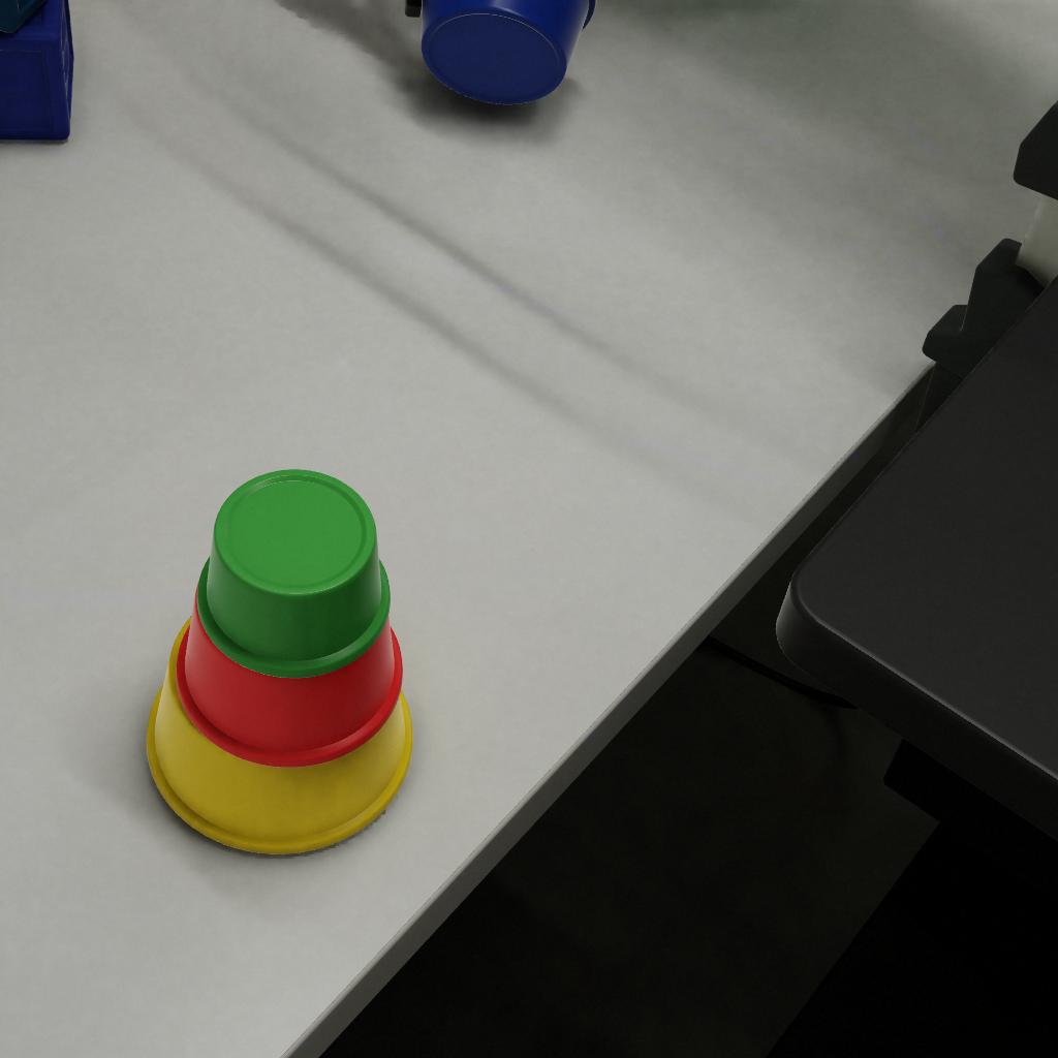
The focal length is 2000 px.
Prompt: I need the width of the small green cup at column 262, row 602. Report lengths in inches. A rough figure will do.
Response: I'd put it at 2 in.

